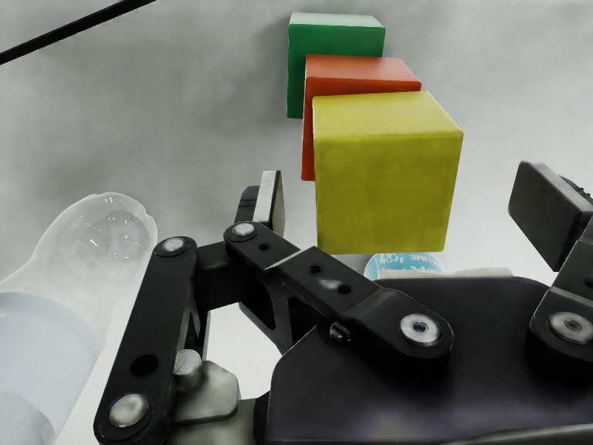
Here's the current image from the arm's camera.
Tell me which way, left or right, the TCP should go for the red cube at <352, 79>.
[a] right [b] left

b

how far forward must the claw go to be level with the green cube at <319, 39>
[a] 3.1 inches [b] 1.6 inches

a

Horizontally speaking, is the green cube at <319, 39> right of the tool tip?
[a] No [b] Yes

a

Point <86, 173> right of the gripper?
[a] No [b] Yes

a

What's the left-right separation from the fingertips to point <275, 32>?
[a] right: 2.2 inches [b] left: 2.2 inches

b

